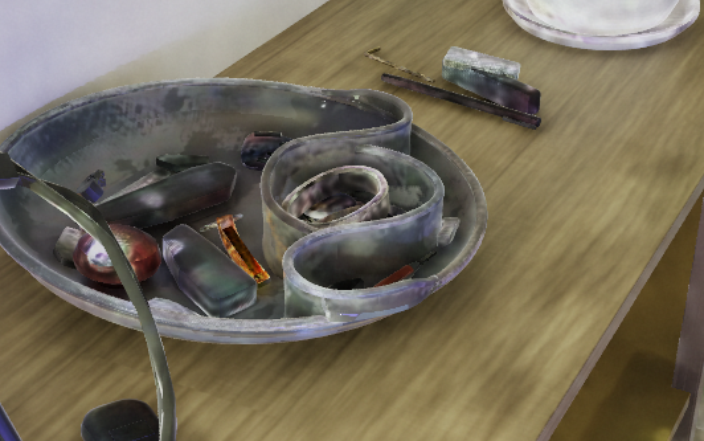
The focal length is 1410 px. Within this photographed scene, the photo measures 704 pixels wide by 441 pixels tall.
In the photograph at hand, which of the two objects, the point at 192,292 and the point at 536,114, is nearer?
the point at 192,292

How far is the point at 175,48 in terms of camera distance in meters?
0.973

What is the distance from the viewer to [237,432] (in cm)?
67.2

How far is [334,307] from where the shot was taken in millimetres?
684

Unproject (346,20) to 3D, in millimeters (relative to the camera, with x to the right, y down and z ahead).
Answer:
(-5, -160, 1130)

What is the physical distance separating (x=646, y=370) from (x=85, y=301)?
28.87 inches

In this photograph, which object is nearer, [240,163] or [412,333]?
[412,333]

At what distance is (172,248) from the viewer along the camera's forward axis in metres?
0.770

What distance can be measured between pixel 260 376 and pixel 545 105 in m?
0.378

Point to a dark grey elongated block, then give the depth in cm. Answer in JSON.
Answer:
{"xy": [158, 197], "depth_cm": 82.1}

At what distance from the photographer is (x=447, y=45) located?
1090mm

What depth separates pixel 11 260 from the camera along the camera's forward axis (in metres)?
0.802

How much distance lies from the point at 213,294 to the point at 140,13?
0.272 meters

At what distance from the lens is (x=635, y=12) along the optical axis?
3.553 feet

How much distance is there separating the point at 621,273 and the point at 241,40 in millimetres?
381

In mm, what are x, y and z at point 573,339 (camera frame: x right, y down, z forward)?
(118, 63, 745)

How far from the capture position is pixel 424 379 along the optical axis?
28.01 inches

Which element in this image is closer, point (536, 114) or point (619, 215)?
point (619, 215)
